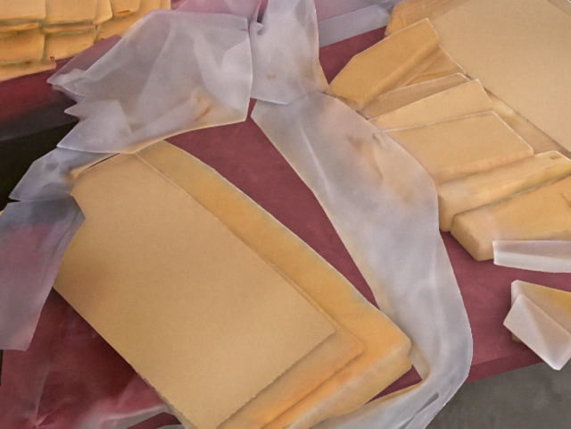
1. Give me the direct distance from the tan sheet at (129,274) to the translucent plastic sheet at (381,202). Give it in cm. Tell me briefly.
Somewhere around 43 centimetres.
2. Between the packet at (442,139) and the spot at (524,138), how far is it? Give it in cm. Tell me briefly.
Looks like 16 centimetres.
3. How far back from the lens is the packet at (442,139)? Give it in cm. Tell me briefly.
I'd say 199 centimetres.
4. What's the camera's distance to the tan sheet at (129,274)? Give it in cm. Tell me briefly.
That's 188 centimetres.
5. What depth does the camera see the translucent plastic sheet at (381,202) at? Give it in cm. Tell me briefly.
It's 191 centimetres away.
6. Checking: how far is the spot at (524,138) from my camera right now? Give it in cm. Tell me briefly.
Roughly 204 centimetres from the viewpoint.
